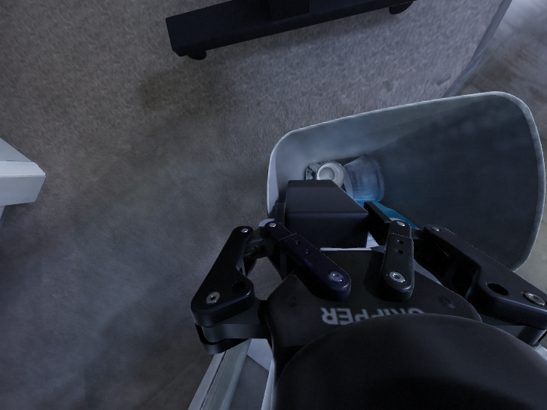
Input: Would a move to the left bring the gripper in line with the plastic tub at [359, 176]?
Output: No
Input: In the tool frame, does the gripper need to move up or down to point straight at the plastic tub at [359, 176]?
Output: Down.
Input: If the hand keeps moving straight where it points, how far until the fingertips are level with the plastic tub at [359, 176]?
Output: 21.9 centimetres forward.
